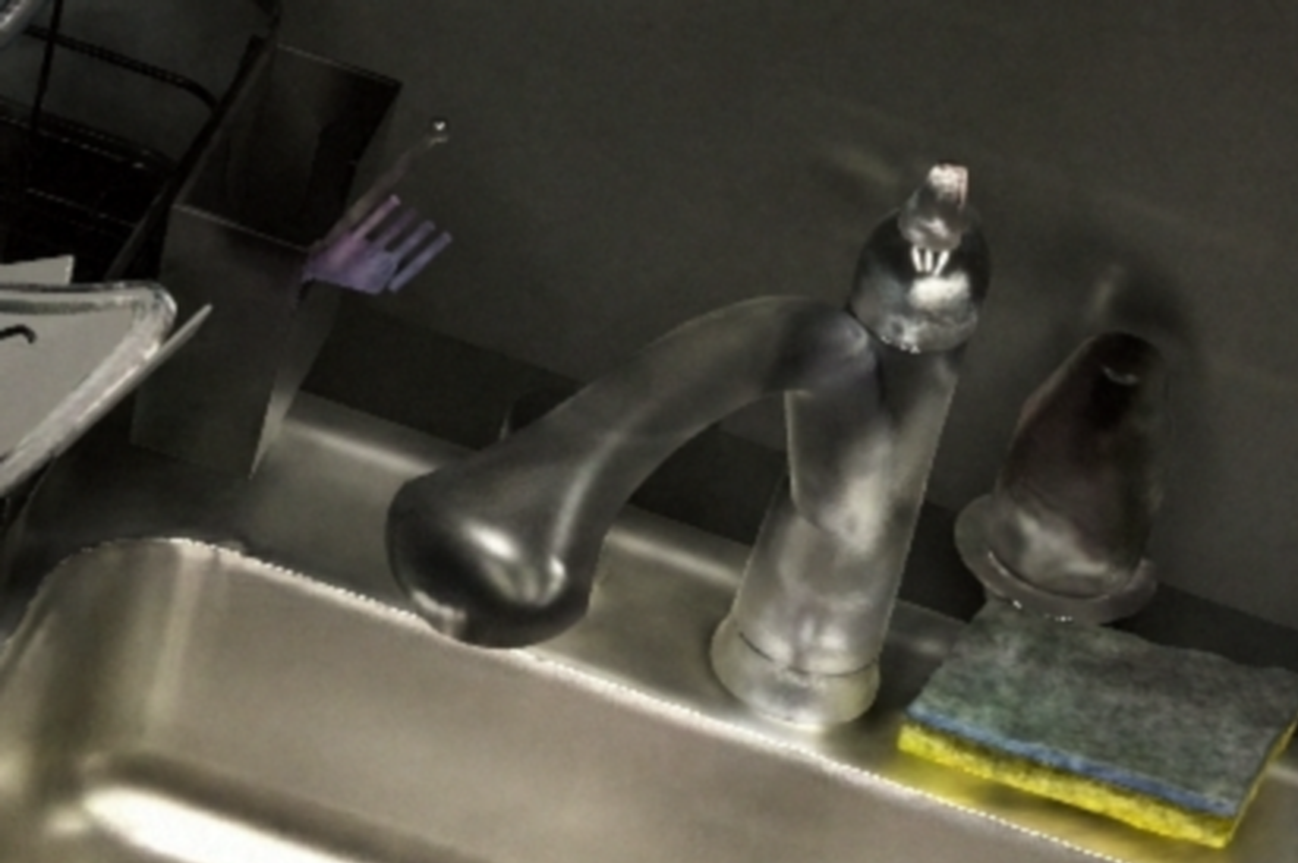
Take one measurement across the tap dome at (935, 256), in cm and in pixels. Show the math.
Actual size ≈ 4.0 cm
Endpoints: (870, 234), (991, 275)
Size in pixels = sqrt((991 - 870)^2 + (275 - 234)^2) = 128 px
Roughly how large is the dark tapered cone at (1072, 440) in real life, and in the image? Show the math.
Actual size ≈ 9.7 cm
Endpoints: (1046, 616), (1087, 340)
Size in pixels = sqrt((1087 - 1046)^2 + (616 - 340)^2) = 279 px
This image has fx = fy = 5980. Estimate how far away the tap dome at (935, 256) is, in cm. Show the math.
Distance from the camera = focal length * actual size / size in pixels = 5980 * 4.0 / 128 = 186.9 cm
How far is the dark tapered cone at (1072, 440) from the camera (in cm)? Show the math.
Distance from the camera = focal length * actual size / size in pixels = 5980 * 9.7 / 279 = 207.9 cm
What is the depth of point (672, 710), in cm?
195.5
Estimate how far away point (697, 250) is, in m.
2.05
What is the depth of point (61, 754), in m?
2.00
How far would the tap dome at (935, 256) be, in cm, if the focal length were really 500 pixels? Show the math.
Distance from the camera = focal length * actual size / size in pixels = 500 * 4.0 / 128 = 15.6 cm
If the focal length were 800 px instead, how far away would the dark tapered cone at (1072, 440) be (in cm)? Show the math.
Distance from the camera = focal length * actual size / size in pixels = 800 * 9.7 / 279 = 27.8 cm
